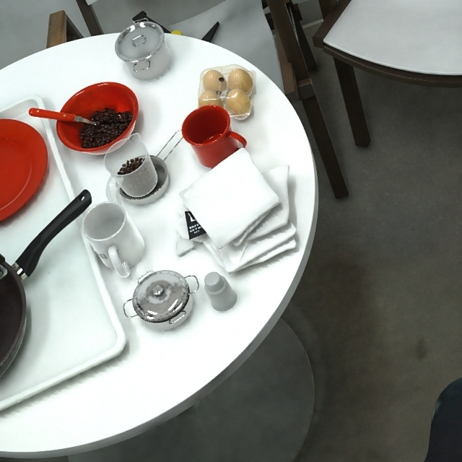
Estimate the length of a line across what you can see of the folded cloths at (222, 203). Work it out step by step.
Real size ≈ 13.8 cm
Edge pixels: (198, 222), (262, 173)
Size in pixels = √((262 − 198)² + (222 − 173)²) = 81 px
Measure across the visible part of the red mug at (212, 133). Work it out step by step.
Real size ≈ 8.6 cm
Edge pixels: (191, 147), (230, 122)
Size in pixels = √((230 − 191)² + (147 − 122)²) = 46 px
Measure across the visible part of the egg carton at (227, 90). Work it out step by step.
Real size ≈ 10.3 cm
Edge pixels: (198, 88), (254, 93)
Size in pixels = √((254 − 198)² + (93 − 88)²) = 56 px
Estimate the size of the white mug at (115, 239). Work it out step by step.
Real size ≈ 12.5 cm
Edge pixels: (93, 206), (133, 264)
Size in pixels = √((133 − 93)² + (264 − 206)²) = 70 px
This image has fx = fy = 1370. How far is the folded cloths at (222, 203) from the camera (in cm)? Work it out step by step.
Depth = focal length × real size ÷ size in pixels = 1370 × 13.8 ÷ 81 = 233.4 cm
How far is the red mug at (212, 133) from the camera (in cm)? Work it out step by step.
Depth = focal length × real size ÷ size in pixels = 1370 × 8.6 ÷ 46 = 256.1 cm
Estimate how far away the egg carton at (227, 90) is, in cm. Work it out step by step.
Depth = focal length × real size ÷ size in pixels = 1370 × 10.3 ÷ 56 = 252.0 cm
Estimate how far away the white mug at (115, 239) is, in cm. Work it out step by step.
Depth = focal length × real size ÷ size in pixels = 1370 × 12.5 ÷ 70 = 244.6 cm
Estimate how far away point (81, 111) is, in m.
2.611
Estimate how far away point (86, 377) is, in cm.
230.5
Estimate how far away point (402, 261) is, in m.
3.104
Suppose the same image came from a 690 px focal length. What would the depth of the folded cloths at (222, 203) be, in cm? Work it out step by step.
Depth = focal length × real size ÷ size in pixels = 690 × 13.8 ÷ 81 = 117.6 cm
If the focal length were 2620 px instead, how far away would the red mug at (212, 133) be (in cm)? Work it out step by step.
Depth = focal length × real size ÷ size in pixels = 2620 × 8.6 ÷ 46 = 489.8 cm
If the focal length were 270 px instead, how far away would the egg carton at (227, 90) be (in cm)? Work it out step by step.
Depth = focal length × real size ÷ size in pixels = 270 × 10.3 ÷ 56 = 49.7 cm
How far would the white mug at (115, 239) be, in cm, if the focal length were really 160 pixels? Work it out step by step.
Depth = focal length × real size ÷ size in pixels = 160 × 12.5 ÷ 70 = 28.6 cm
